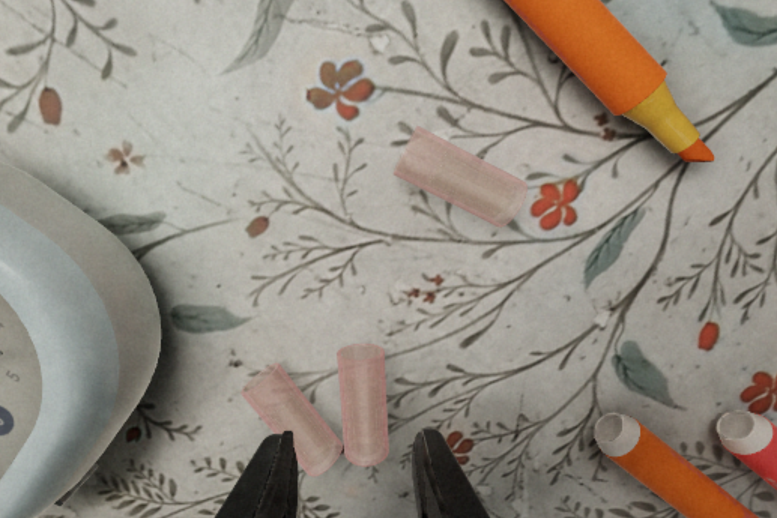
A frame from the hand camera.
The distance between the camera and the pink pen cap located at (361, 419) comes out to 13.6 cm.
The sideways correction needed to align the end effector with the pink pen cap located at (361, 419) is 0.2 cm right.
